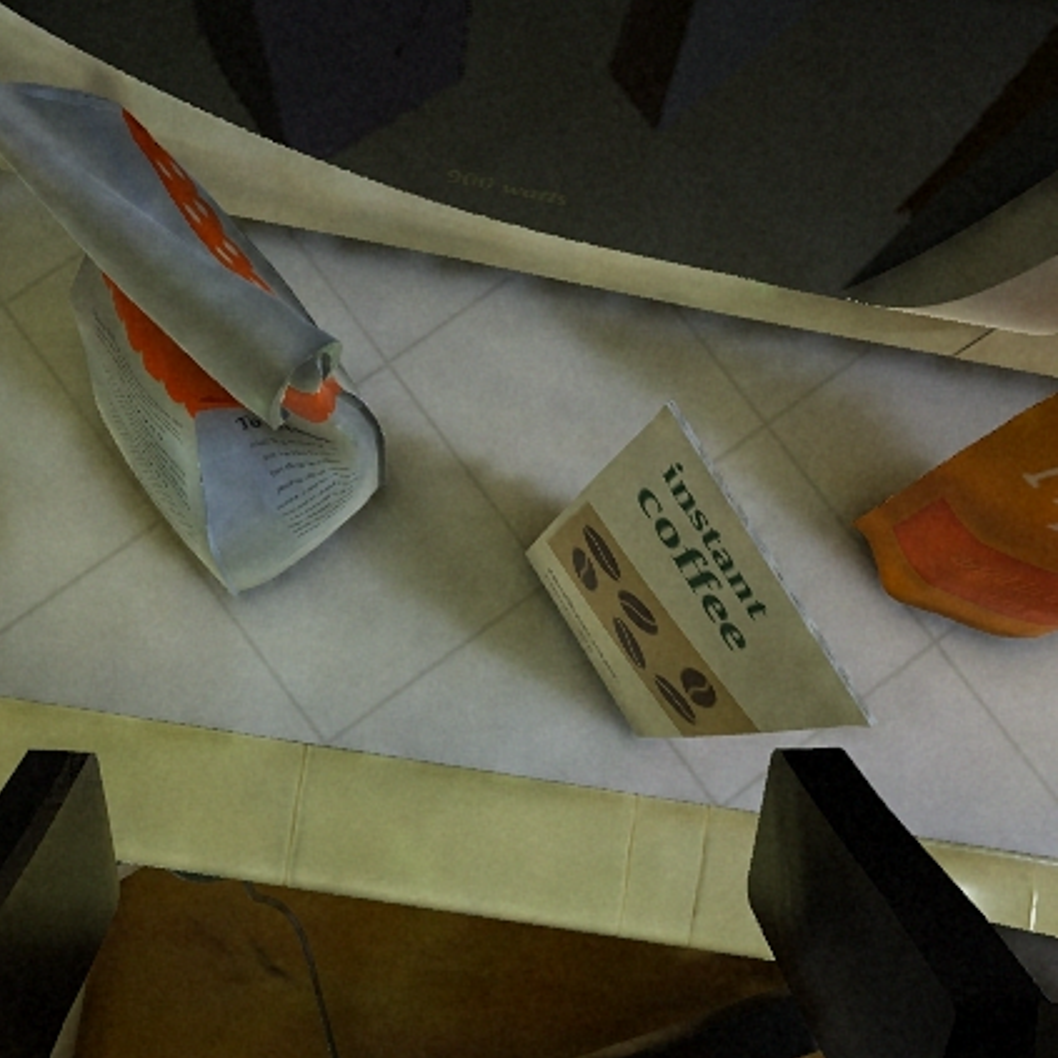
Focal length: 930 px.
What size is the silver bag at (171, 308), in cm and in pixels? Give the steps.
Real span ≈ 16.2 cm
Edges: (20, 82), (325, 538)
Span in pixels = √((325 − 20)² + (538 − 82)²) = 549 px
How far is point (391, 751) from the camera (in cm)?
35.6
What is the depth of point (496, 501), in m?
0.366
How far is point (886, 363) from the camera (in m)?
0.375
